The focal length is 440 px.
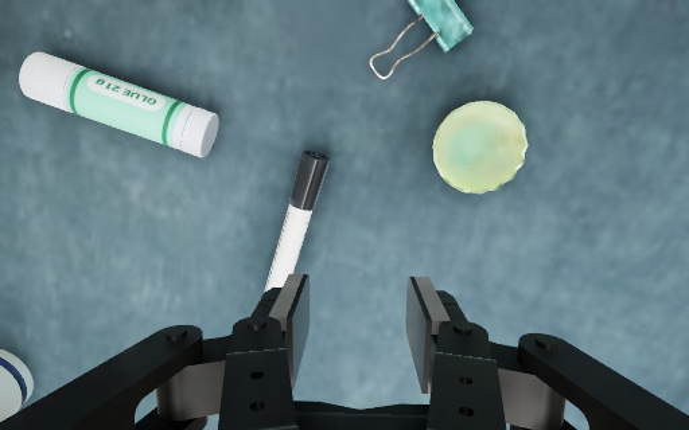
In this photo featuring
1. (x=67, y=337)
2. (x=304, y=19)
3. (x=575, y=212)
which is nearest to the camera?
(x=304, y=19)

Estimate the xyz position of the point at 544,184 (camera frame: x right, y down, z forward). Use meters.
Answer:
(0.115, -0.017, 0.255)

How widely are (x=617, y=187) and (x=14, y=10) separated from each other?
345 millimetres

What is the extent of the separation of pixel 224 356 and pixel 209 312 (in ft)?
0.646

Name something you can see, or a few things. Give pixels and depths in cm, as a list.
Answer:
- black-capped marker (292, 229): 25.4 cm
- teal binder clip (452, 19): 21.9 cm
- yellow-green disc (494, 148): 24.4 cm

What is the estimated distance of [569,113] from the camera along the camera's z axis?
0.241 meters

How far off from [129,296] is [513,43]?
0.905 feet

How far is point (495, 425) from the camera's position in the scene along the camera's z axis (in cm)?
7.0

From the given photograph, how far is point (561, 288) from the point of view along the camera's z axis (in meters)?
0.276

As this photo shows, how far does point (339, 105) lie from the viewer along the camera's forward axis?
0.245 metres

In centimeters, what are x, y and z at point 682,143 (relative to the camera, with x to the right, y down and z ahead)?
(18.7, -4.0, 24.4)

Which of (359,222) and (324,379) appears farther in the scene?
(324,379)

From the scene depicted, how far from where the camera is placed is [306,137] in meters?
0.252

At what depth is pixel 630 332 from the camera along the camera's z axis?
0.284 m

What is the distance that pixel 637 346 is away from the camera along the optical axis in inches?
11.31

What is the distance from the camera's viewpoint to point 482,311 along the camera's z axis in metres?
0.283

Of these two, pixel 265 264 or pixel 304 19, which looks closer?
pixel 304 19
